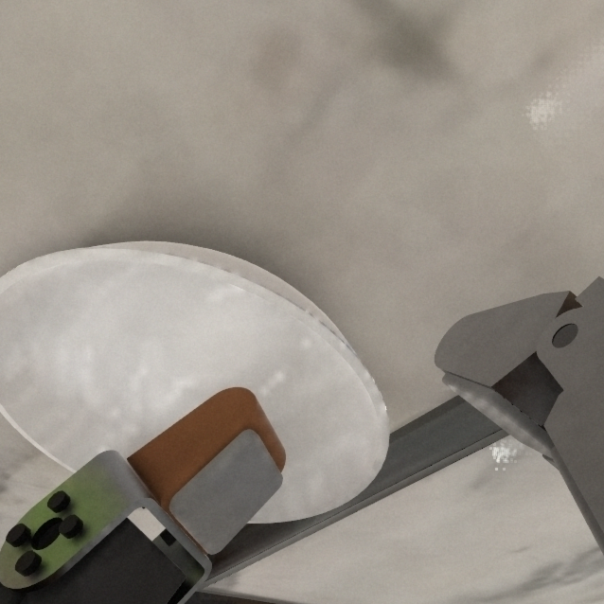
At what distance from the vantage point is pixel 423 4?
0.09m

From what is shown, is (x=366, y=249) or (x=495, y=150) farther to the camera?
(x=366, y=249)

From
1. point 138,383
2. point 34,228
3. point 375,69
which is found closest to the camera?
point 375,69

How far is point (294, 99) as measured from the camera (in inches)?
4.08

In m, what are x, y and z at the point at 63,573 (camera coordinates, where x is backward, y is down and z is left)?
(-0.093, 0.050, 0.044)

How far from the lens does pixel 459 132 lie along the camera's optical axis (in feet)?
0.36

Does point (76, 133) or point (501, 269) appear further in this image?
point (501, 269)

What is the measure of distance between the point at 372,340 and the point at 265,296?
0.08 metres

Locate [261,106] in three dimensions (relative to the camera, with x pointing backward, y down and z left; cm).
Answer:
(-10.5, -4.6, 0.9)

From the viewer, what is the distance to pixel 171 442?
115mm

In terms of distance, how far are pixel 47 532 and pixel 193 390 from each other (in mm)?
73

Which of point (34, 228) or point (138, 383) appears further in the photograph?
point (138, 383)

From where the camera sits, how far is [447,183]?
0.12m

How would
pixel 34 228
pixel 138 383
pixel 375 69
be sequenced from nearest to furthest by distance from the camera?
1. pixel 375 69
2. pixel 34 228
3. pixel 138 383

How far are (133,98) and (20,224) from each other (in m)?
0.05

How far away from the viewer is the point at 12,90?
10.3cm

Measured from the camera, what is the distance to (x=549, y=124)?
0.11m

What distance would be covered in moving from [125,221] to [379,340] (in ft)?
0.30

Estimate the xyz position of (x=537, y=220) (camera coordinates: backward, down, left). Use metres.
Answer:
(-0.128, -0.024, -0.070)

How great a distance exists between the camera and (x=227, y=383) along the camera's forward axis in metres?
0.17

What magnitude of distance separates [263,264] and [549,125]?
86 millimetres

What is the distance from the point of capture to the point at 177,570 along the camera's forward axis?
0.11m
